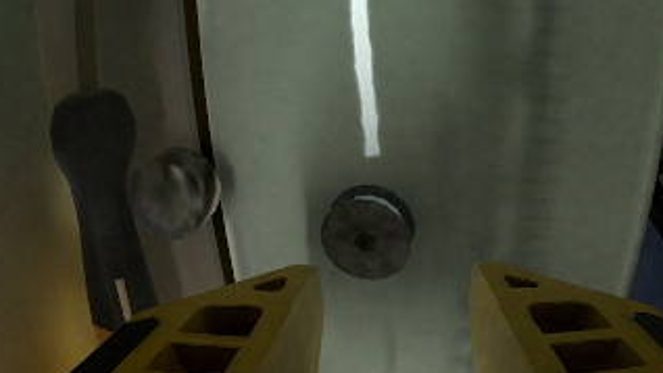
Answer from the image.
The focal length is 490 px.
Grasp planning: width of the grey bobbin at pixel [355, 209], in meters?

0.02 m

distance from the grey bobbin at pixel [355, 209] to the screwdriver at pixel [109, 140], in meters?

0.06 m

